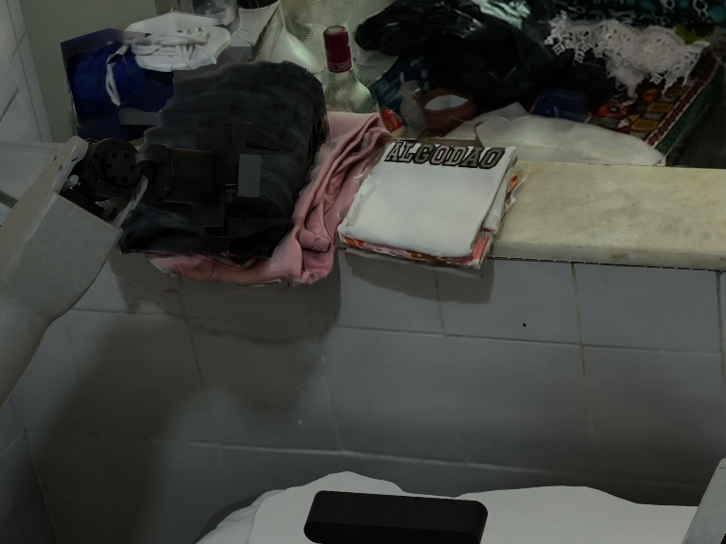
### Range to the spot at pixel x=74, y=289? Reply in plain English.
The spot at pixel x=74, y=289 sits 8 ft from the camera.

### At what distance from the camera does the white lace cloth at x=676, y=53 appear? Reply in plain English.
The depth at the white lace cloth at x=676, y=53 is 12 ft.

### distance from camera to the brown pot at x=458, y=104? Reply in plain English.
From where the picture was taken, the brown pot at x=458, y=104 is about 12 ft away.

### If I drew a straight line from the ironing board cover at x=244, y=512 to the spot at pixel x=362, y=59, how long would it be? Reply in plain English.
The ironing board cover at x=244, y=512 and the spot at pixel x=362, y=59 sit about 3 ft from each other.

